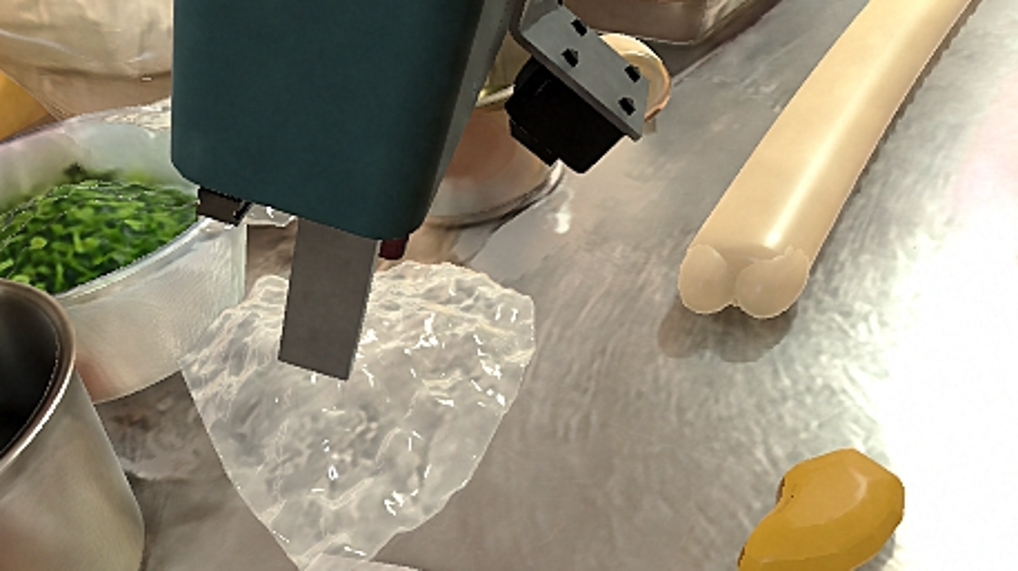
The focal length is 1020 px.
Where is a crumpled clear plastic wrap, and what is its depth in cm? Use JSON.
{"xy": [456, 394], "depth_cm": 42.8}
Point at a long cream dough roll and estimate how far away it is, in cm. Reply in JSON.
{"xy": [734, 252], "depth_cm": 44.9}
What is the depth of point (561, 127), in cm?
22.2
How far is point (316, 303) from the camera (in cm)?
23.7
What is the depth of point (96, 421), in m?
0.373
